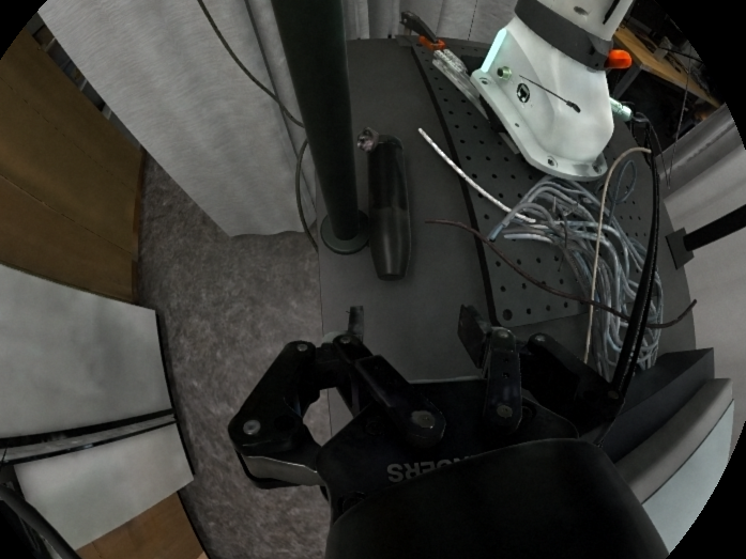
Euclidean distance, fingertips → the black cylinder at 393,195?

129 mm

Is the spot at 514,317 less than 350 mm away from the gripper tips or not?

yes

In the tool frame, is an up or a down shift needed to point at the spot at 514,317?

down

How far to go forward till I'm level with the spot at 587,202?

109 mm

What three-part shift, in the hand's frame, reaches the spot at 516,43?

right: 139 mm, up: 258 mm and forward: 121 mm

